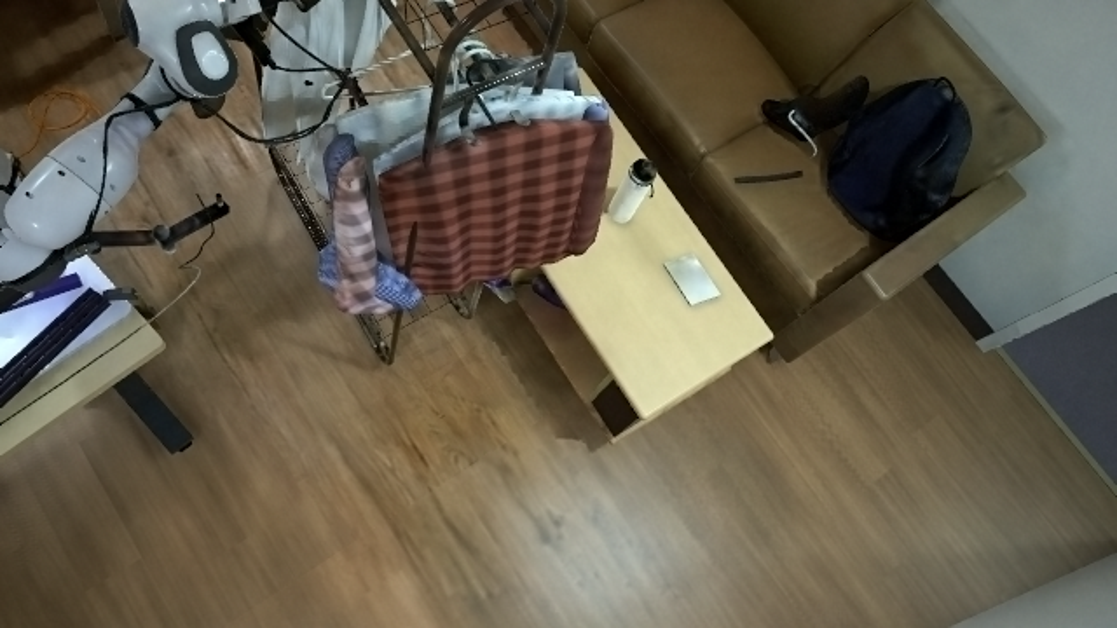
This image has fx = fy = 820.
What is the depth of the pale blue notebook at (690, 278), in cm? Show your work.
Actual span ≈ 14.8 cm
Endpoints: (677, 258), (704, 299)
Apparent span = √((704 − 677)² + (299 − 258)²) = 49 px
Distance = focal length × actual span / apparent span = 820 × 14.8 / 49 = 247.7 cm
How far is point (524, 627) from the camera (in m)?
2.403
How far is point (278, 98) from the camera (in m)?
1.798
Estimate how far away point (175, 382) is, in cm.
244.4
